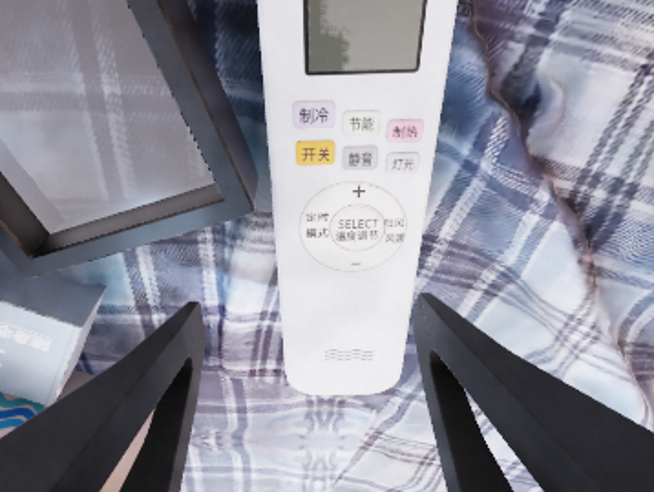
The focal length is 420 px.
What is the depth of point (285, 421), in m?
0.19
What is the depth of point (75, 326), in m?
0.13
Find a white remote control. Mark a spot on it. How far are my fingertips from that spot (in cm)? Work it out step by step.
Where the fingertips would meet: at (308, 316), depth ≈ 11.6 cm
White remote control: at (344, 266), depth ≈ 12.2 cm
Forward = object depth − fingertip depth = 12.2 − 11.6 = 0.6 cm
Right of the fingertips ≈ 1.1 cm
Down from the fingertips ≈ -1.3 cm
Straight-line distance = √(forward² + right² + down²) = √(0.6² + 1.1² + (-1.3)²) = 1.8 cm
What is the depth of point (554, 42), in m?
0.10
